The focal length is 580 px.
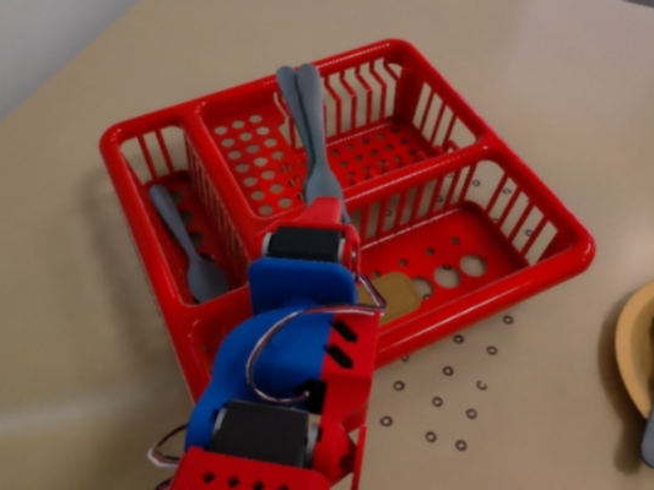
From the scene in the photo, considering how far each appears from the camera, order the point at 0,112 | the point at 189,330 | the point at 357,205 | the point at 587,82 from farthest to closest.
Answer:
the point at 0,112, the point at 587,82, the point at 357,205, the point at 189,330

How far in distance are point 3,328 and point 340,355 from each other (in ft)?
1.063

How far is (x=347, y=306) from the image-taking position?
0.236 meters

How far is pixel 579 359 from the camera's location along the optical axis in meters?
0.425

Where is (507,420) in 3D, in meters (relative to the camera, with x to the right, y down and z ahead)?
(0.123, 0.120, 0.399)

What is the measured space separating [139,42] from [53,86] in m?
0.106

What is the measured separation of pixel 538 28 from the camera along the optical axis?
654mm

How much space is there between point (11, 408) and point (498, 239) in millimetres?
390

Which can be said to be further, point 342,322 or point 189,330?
point 189,330

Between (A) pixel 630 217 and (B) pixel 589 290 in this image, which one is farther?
(A) pixel 630 217

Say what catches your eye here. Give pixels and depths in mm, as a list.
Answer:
- red dish rack (438, 317): 363 mm
- grey spoon (204, 279): 453 mm

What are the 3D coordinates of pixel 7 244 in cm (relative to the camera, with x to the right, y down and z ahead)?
(-26.8, -0.1, 47.9)

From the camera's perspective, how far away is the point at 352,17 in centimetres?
66.5

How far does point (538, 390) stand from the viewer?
1.351 ft

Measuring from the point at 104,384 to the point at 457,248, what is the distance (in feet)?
0.951

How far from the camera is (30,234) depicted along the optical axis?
48.5 centimetres

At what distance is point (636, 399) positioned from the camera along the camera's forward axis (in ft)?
1.288

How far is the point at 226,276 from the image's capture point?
45.8 centimetres
